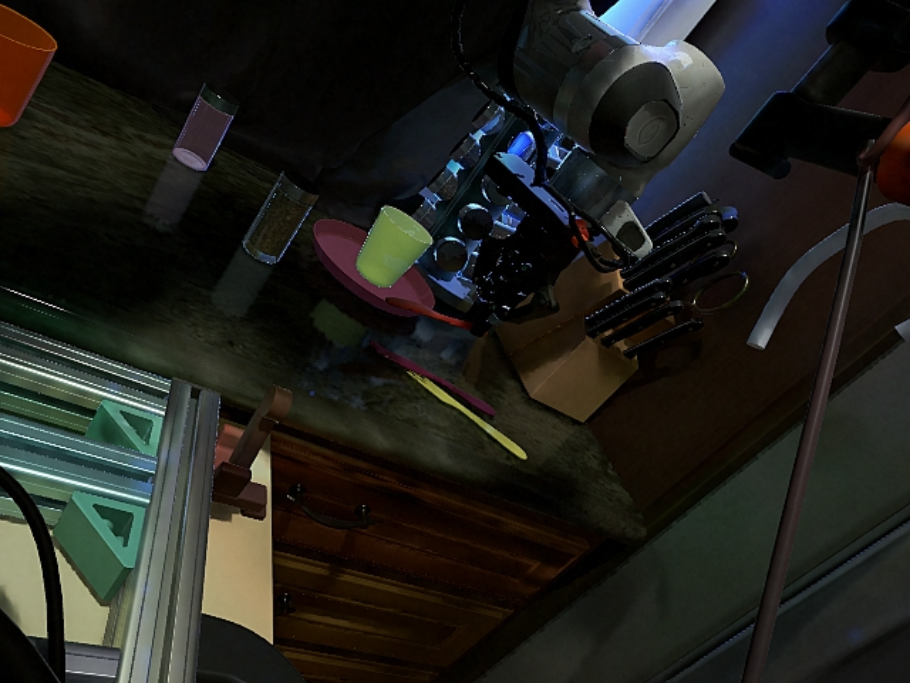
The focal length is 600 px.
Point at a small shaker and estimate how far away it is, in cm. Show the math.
Location: (282, 226)
Endpoints: (255, 257), (292, 197)
Apparent size = sqrt((292 - 255)^2 + (257 - 197)^2) = 70 px
True size: about 7.7 cm
Depth = focal length * true size / apparent size = 600 * 7.7 / 70 = 66.0 cm
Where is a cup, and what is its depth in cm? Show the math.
Location: (400, 235)
Endpoints: (369, 230), (409, 267)
Apparent size = sqrt((409 - 369)^2 + (267 - 230)^2) = 54 px
True size: about 6.7 cm
Depth = focal length * true size / apparent size = 600 * 6.7 / 54 = 74.4 cm
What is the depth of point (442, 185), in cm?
88.1
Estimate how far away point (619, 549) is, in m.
0.731
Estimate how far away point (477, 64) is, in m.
0.902
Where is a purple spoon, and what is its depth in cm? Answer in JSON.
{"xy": [400, 359], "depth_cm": 63.4}
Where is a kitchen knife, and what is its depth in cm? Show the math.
Location: (701, 242)
Endpoints: (622, 286), (724, 233)
Apparent size = sqrt((724 - 622)^2 + (286 - 233)^2) = 115 px
True size: about 12.4 cm
Depth = focal length * true size / apparent size = 600 * 12.4 / 115 = 64.7 cm
